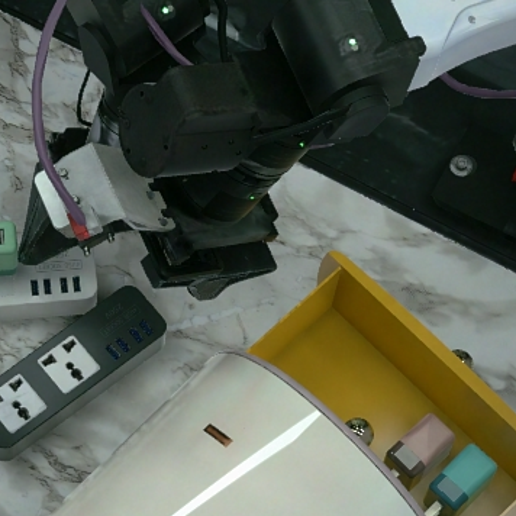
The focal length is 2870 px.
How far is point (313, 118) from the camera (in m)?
1.74
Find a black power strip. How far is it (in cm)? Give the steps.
Position in the image: (34, 408)
Edge pixels: (39, 346), (83, 407)
Span in the image = √((83 − 39)² + (407 − 346)²) = 75 px
Physical span ≈ 5.6 cm
Distance from the camera = focal length × physical span / span in the image = 2870 × 5.6 / 75 = 214.3 cm
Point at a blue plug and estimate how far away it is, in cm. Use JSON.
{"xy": [451, 492], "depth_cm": 197.6}
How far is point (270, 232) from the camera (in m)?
1.86
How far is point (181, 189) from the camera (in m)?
1.82
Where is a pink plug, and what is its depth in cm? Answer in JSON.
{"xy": [419, 442], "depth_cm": 198.9}
